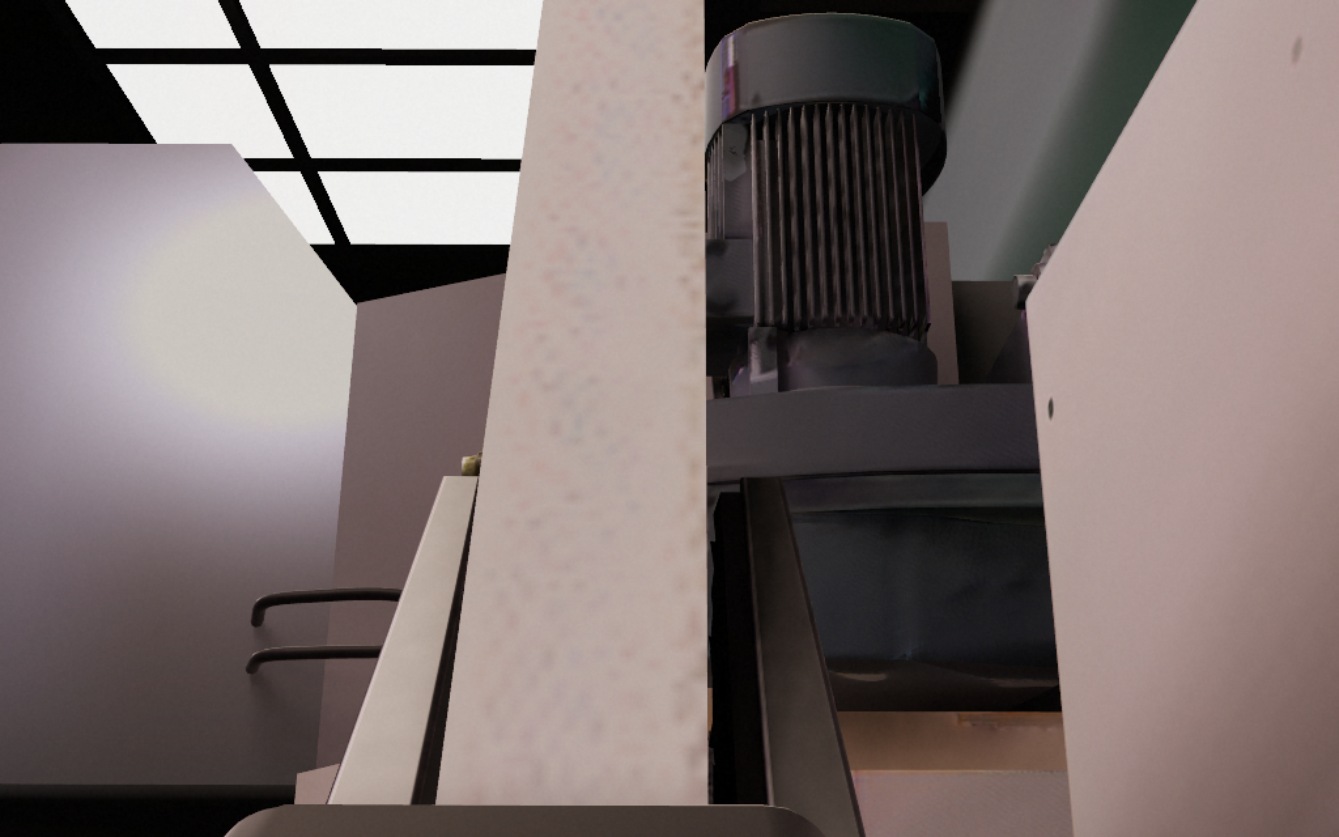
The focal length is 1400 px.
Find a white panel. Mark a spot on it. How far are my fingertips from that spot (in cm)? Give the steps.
Where the fingertips would meet: at (614, 586), depth ≈ 14.0 cm
White panel: at (566, 539), depth ≈ 10.5 cm
Forward = object depth - fingertip depth = 10.5 - 14.0 = -3.5 cm
Right of the fingertips ≈ -0.2 cm
Down from the fingertips ≈ -0.8 cm
Total distance = sqrt(forward^2 + right^2 + down^2) = sqrt((-3.5)^2 + (-0.2)^2 + (-0.8)^2) = 3.6 cm
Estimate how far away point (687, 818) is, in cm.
5.2
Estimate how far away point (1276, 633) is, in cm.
37.7
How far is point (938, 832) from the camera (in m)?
1.040
